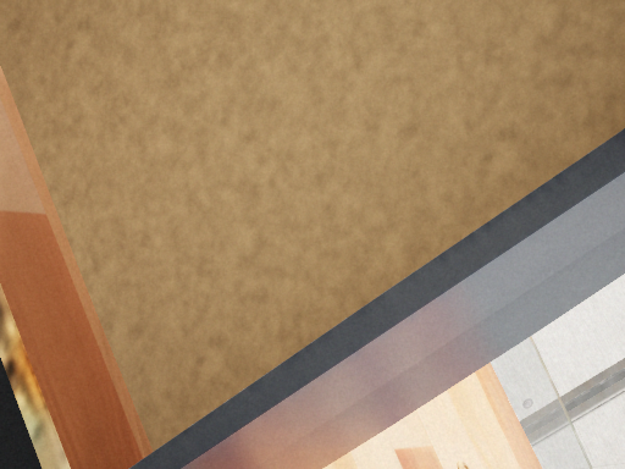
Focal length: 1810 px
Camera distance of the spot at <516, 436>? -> 80.7 cm.
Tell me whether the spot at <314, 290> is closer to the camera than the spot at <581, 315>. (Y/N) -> Y.
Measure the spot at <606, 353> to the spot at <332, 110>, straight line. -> 165.5 cm.
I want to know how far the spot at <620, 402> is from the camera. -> 214.3 cm.
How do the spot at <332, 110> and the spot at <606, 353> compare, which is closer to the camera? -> The spot at <332, 110>.
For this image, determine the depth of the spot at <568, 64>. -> 52.8 cm.
